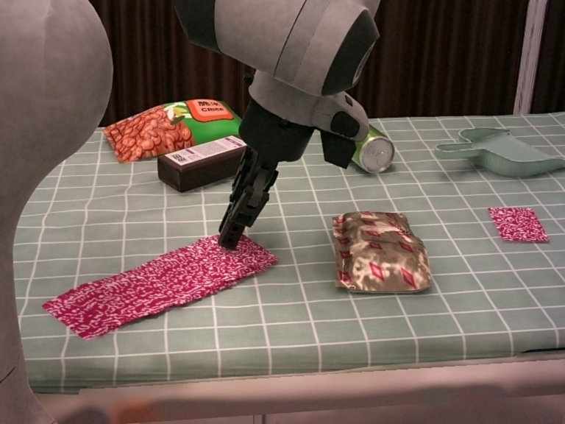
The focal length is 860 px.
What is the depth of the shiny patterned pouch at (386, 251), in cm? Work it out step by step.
True size ≈ 9.7 cm
Endpoints: (335, 254), (425, 250)
Apparent size = √((425 − 335)² + (254 − 250)²) = 90 px
Depth = focal length × true size ÷ apparent size = 860 × 9.7 ÷ 90 = 92.7 cm
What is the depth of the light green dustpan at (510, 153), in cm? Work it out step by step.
True size ≈ 14.3 cm
Endpoints: (458, 138), (559, 168)
Apparent size = √((559 − 458)² + (168 − 138)²) = 105 px
Depth = focal length × true size ÷ apparent size = 860 × 14.3 ÷ 105 = 117.1 cm
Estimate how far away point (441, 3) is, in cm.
152.0
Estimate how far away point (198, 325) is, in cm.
84.3
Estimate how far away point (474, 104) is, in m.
1.646
